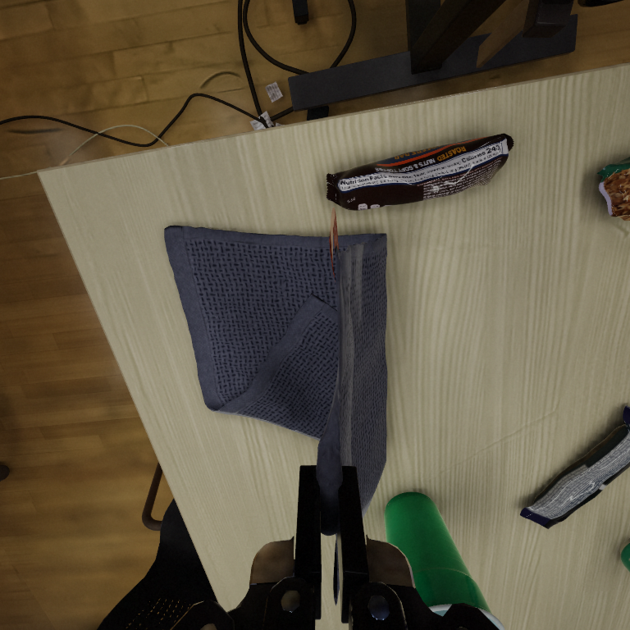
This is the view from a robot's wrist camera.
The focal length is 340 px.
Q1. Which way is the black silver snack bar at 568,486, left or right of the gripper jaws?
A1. right

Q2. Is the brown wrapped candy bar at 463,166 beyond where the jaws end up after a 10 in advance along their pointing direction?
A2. no

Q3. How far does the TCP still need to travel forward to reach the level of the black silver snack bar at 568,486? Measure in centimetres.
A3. 16.0

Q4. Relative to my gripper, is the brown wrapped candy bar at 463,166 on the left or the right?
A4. right

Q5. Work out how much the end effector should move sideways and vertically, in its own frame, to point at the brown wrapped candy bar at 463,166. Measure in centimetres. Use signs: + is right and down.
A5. (9.4, -11.4)

